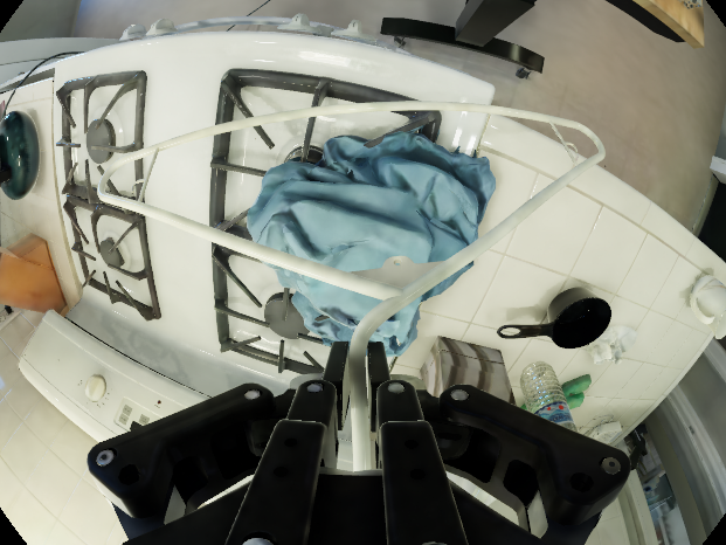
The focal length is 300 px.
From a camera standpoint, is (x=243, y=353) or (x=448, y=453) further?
(x=243, y=353)

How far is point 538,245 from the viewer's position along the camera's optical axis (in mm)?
334

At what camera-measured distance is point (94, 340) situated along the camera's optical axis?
408mm

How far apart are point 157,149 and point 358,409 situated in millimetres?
214

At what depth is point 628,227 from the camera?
0.299m

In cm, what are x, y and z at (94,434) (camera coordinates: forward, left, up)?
(31.0, 46.0, -27.8)

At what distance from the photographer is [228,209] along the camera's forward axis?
14.97 inches

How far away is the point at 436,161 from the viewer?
282 mm

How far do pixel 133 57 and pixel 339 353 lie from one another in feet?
1.606

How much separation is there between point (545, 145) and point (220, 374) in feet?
2.087

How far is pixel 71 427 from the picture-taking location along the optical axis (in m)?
0.348

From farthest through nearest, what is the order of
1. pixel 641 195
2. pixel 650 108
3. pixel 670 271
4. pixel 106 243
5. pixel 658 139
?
pixel 658 139 → pixel 650 108 → pixel 106 243 → pixel 670 271 → pixel 641 195

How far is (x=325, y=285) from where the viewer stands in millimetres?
301

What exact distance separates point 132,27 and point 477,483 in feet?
2.199

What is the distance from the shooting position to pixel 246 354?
1.653 feet

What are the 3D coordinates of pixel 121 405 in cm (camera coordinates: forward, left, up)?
(36.1, 41.5, -22.8)

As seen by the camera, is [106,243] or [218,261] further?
[106,243]
